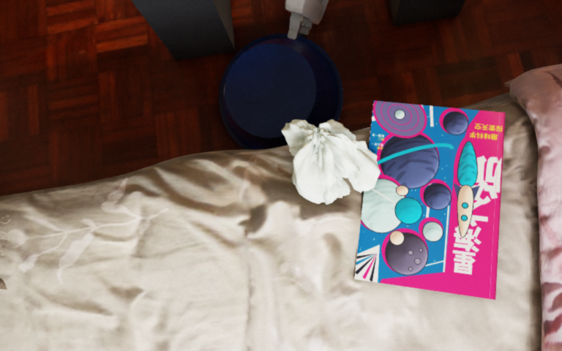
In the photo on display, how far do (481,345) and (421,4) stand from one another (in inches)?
27.65

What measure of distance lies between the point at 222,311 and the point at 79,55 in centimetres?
82.7

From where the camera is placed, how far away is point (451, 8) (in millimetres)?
962

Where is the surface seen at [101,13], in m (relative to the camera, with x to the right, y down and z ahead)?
(-0.437, -0.394, 1.101)

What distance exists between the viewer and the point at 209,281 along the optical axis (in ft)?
1.746

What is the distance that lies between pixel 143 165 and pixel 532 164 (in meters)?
0.771

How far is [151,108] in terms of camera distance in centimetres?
103.5

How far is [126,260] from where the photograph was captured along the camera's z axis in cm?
55.2

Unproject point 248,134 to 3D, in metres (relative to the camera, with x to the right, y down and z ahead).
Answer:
(-0.064, -0.080, 0.893)

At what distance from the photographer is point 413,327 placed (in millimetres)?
509

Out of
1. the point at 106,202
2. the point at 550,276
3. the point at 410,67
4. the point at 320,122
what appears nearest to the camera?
the point at 550,276

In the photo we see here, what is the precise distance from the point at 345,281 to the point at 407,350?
10.1 centimetres

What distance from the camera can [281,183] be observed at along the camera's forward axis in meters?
0.526

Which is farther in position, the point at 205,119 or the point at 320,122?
the point at 205,119

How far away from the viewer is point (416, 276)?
0.498 m

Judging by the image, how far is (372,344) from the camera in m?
0.499

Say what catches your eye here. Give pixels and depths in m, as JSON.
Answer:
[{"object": "colourful book", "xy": [440, 193], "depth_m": 0.513}]

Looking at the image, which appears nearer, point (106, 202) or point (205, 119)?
point (106, 202)
